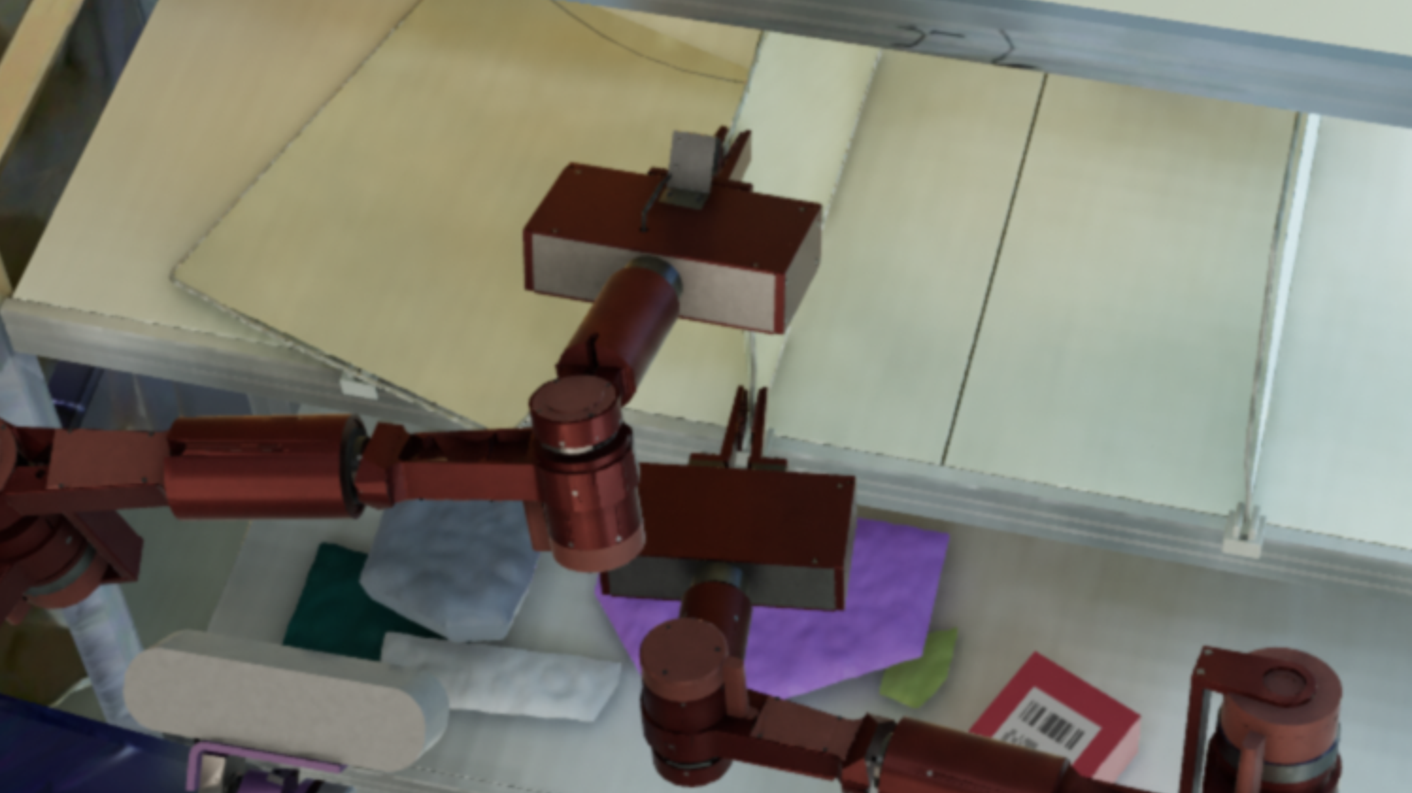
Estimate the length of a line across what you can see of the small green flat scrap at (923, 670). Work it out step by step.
Real span: about 7.9 cm
Endpoints: (889, 698), (955, 644)
Apparent span = sqrt((955 - 889)^2 + (698 - 644)^2) = 85 px
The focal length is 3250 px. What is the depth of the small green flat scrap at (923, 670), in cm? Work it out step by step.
Distance = focal length * real span / apparent span = 3250 * 7.9 / 85 = 302.1 cm
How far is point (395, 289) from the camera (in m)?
2.332
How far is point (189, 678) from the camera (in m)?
1.601
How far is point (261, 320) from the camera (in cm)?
231.6
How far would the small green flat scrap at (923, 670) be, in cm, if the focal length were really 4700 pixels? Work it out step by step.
Distance = focal length * real span / apparent span = 4700 * 7.9 / 85 = 436.8 cm
